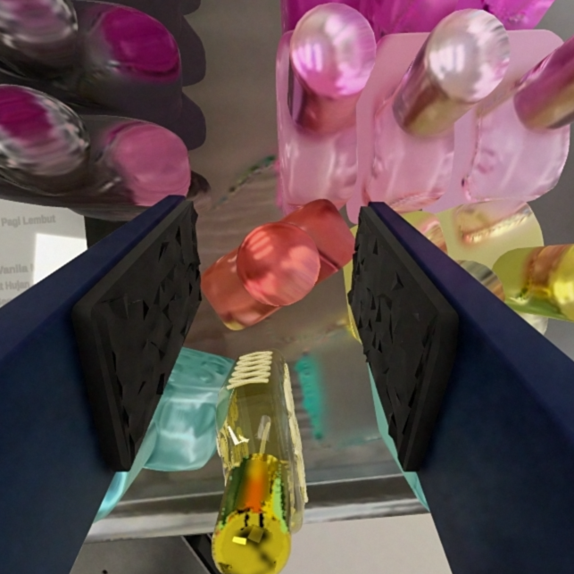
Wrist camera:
Of the red perfume bottle located at 301,246 and the gold cylinder located at 263,479, which has the smaller depth? -> the red perfume bottle
What's the camera depth reading for the pink bottles located at 326,122? -> 11.3 centimetres
Find the distance between the spot at 356,313 and the camera. -> 8.5 centimetres
Please compute the straight-line distance between the red perfume bottle located at 301,246 and the pink bottles located at 326,122. -> 4.5 centimetres
How far back from the lens is the yellow glass perfume bottle located at 253,409? -> 13.4 centimetres
Is the spot at 391,12 more distant from the camera than 5.6 centimetres? (Y/N) -> Y
Which of these two is further from the camera: the spot at 481,120, the spot at 26,248? -> the spot at 26,248
Nearer to camera: the spot at 519,233, or the spot at 413,92? -> the spot at 413,92
